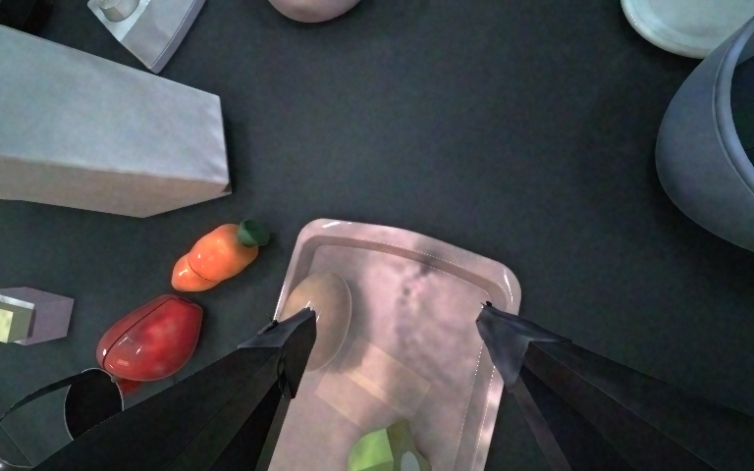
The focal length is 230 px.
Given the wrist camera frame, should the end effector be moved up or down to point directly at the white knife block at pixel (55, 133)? Up
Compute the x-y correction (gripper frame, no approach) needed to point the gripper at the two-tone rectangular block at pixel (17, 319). 11.7 inches left / 2.8 inches down
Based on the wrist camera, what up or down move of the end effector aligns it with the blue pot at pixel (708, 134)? 2.7 inches up
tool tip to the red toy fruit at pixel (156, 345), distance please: 6.6 inches
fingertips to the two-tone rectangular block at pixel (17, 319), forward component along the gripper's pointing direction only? 2.9 inches
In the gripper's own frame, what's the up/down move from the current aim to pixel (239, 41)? 5.4 inches up
